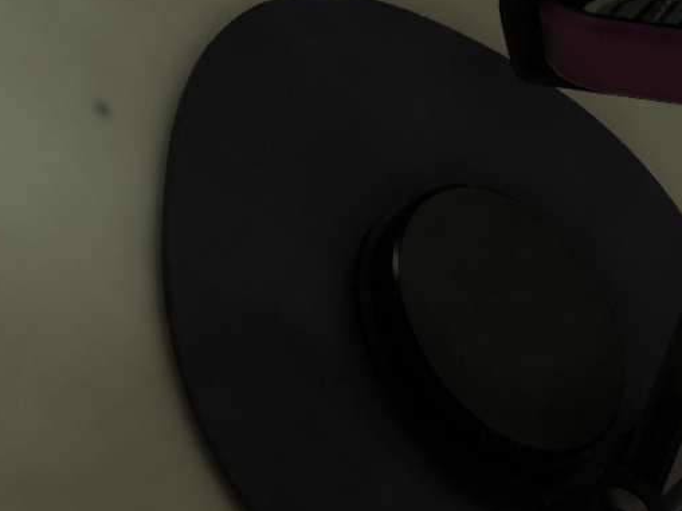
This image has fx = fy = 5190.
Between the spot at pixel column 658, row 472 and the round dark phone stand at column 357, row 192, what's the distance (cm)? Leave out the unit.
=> 4.5
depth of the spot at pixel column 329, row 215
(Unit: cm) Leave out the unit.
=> 56.0
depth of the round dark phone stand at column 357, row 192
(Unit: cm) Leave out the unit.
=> 56.5
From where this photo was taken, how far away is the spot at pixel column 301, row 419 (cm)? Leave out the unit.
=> 54.3
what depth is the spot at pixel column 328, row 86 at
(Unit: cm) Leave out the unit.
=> 57.0
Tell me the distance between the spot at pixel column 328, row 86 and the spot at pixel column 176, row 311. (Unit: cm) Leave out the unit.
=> 4.3
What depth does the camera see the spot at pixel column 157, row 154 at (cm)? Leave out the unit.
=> 55.1
